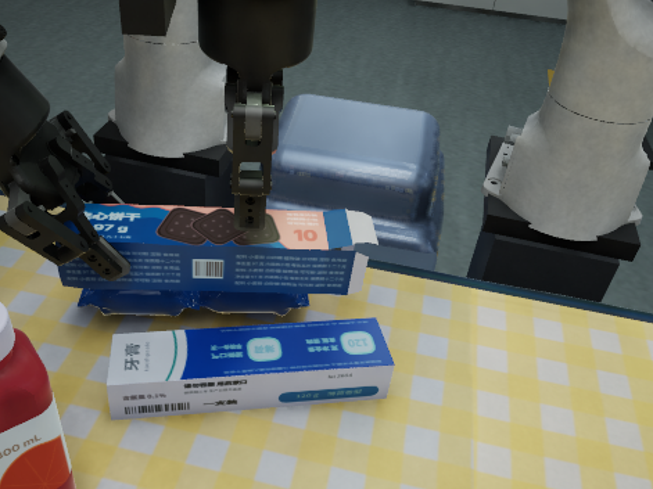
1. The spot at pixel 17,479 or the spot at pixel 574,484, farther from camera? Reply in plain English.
The more distant is the spot at pixel 574,484.
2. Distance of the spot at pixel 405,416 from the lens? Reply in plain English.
22.0 inches from the camera.
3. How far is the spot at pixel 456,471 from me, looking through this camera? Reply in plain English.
Looks like 20.6 inches.
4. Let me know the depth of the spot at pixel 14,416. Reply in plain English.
Somewhere near 14.1 inches.
